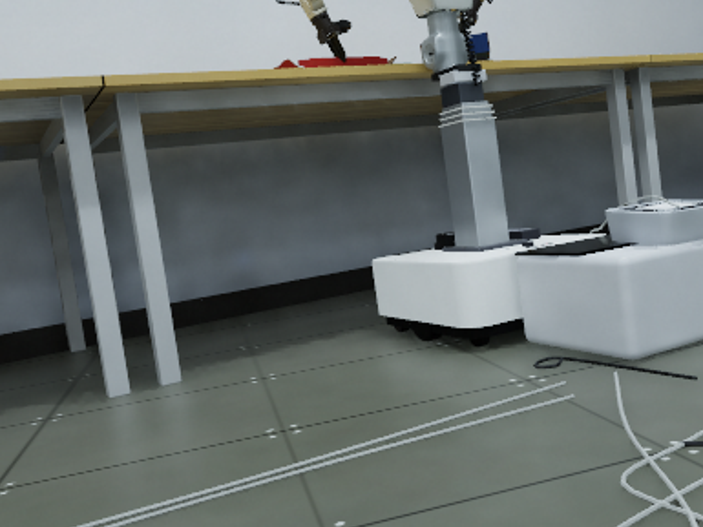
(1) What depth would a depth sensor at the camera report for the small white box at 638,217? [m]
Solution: 1.65 m
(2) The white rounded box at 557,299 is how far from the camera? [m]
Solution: 1.71 m
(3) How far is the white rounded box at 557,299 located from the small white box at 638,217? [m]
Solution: 0.25 m
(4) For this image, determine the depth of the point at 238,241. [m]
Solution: 3.16 m
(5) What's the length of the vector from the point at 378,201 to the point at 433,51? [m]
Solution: 1.34 m
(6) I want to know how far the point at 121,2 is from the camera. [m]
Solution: 2.95 m
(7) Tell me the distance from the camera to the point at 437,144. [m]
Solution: 3.57 m
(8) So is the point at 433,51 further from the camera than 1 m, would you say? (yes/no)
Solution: Yes
